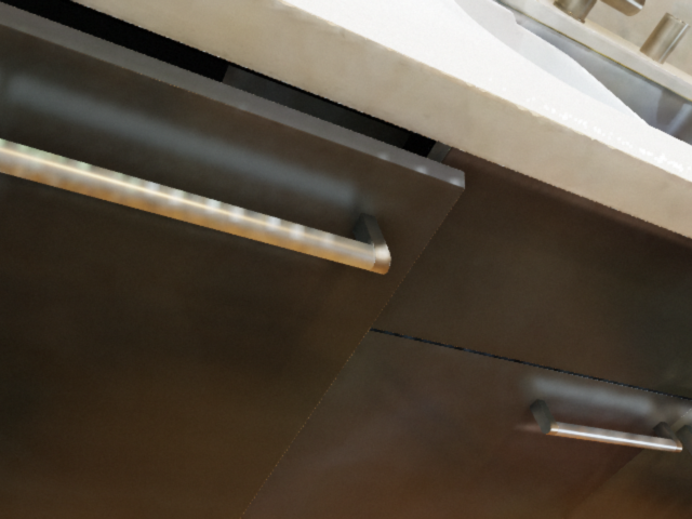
pixel (331, 306) depth value (inches)	14.6
pixel (428, 54) distance to camera (inches)	13.4
depth at pixel (311, 210) (inches)	12.8
